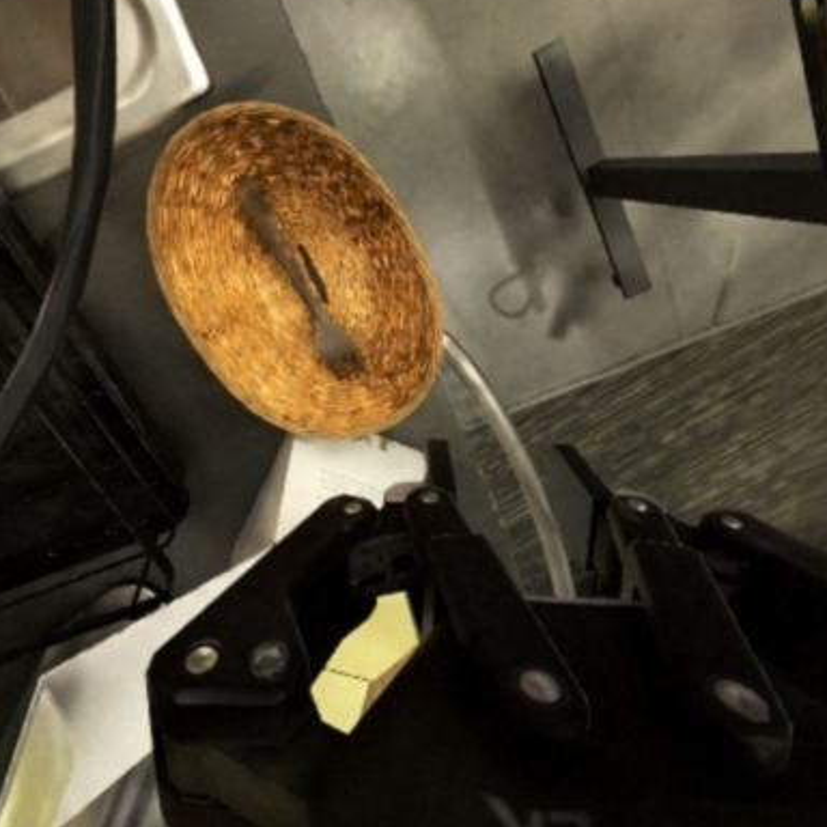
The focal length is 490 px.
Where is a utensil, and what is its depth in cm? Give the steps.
Location: (334, 337)
Endpoints: (243, 177), (344, 361)
Size in pixels = √((344 - 243)² + (361 - 177)²) = 210 px
Physical size ≈ 14.5 cm
Depth = focal length · physical size / size in pixels = 490 · 14.5 / 210 = 33.8 cm
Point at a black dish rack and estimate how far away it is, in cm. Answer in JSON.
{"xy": [48, 410], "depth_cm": 26.4}
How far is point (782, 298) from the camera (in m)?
1.321
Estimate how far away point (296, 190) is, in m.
0.343
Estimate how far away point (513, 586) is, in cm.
8.3
